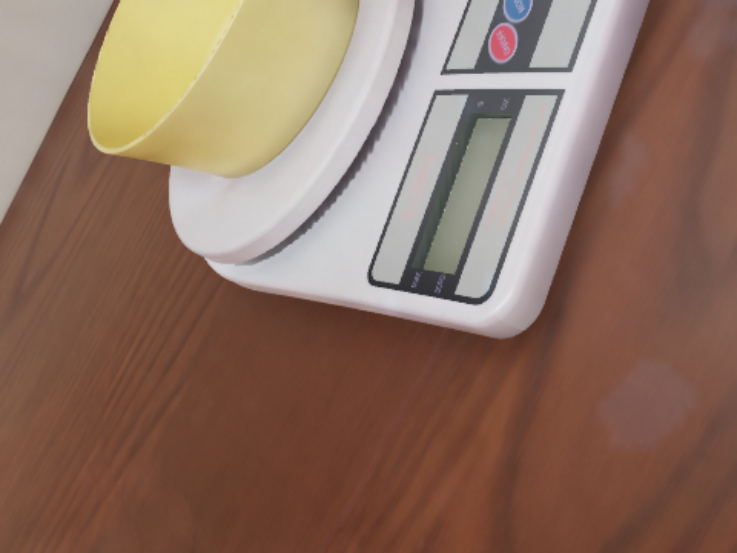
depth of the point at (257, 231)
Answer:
Roughly 16.2 in.
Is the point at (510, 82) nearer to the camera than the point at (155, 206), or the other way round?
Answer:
The point at (510, 82).
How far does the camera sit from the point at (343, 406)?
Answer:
Roughly 15.7 in.
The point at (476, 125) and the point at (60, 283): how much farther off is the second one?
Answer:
Roughly 11.3 in.
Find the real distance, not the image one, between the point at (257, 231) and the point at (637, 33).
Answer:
Roughly 5.7 in.
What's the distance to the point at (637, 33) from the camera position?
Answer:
Roughly 13.7 in.
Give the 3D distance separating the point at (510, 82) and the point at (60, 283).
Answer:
Roughly 14.7 in.
